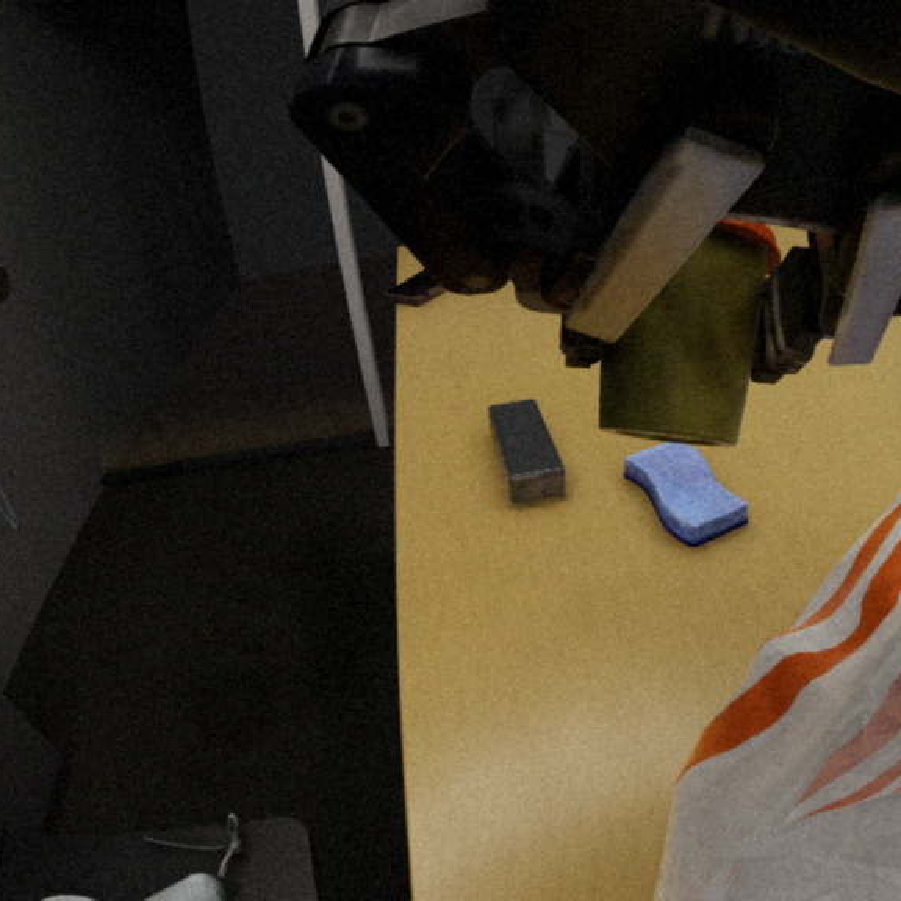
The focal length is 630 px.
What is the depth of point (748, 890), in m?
0.262
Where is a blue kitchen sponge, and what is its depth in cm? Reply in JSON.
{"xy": [676, 487], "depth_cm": 51.8}
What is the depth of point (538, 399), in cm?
69.7
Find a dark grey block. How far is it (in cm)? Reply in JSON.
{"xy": [527, 470], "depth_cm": 53.9}
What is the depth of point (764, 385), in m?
0.687
